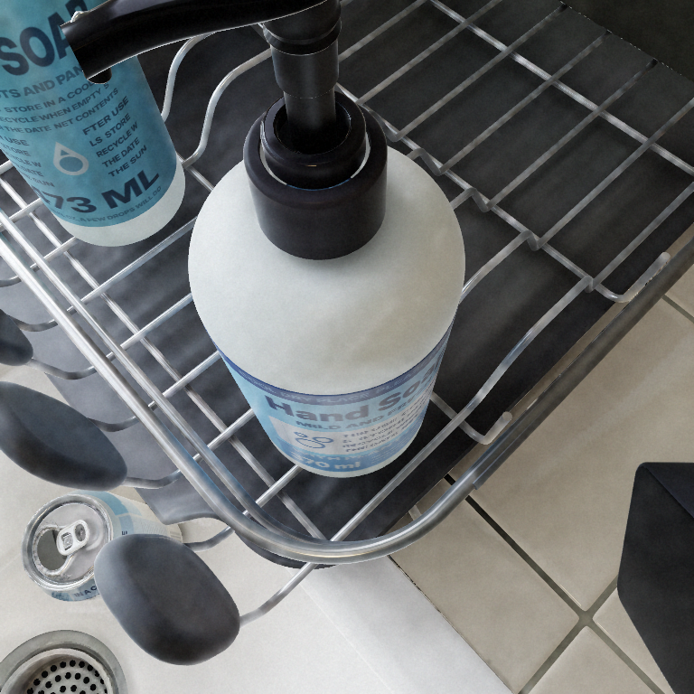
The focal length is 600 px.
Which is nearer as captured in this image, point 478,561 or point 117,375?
point 117,375

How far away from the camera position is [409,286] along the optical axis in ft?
0.415

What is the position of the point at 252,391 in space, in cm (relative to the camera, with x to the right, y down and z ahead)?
(-2.4, 1.2, 15.6)

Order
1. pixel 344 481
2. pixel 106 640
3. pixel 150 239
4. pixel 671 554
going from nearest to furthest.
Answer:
pixel 671 554 → pixel 344 481 → pixel 150 239 → pixel 106 640

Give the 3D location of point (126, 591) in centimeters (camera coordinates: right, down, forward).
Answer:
(-5.1, 5.7, 13.9)

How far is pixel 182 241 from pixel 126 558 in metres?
0.196

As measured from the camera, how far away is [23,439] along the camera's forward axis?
0.156 meters

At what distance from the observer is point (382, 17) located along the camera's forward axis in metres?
0.372

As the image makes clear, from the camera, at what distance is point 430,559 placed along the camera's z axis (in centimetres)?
27.2

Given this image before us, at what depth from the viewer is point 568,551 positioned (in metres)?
0.272

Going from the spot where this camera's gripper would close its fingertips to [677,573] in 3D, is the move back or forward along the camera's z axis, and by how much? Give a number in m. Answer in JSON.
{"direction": "back", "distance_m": 0.026}

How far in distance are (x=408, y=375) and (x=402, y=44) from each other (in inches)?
11.41

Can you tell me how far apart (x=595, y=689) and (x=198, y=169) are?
0.312 metres

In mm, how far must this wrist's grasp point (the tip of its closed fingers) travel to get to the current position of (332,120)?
59

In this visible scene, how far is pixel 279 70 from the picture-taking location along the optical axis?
0.092 metres

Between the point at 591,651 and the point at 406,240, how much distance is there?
0.716ft

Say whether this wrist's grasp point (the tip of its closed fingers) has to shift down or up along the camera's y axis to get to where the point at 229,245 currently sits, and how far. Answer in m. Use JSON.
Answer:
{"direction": "up", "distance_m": 0.042}

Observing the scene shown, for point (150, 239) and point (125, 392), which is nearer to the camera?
point (125, 392)

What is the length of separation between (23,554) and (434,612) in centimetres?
24.3

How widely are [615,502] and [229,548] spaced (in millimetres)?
293

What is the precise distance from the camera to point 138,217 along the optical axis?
26.2cm

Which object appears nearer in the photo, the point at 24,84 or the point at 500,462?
the point at 500,462

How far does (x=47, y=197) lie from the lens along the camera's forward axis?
0.246m

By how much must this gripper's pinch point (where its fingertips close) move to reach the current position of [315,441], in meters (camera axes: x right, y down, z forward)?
(-0.004, 0.008, 0.086)

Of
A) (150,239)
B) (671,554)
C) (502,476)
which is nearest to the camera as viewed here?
(671,554)

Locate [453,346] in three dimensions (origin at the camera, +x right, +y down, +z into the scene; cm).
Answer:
(5.0, 0.0, 28.4)

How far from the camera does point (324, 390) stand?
0.136 m
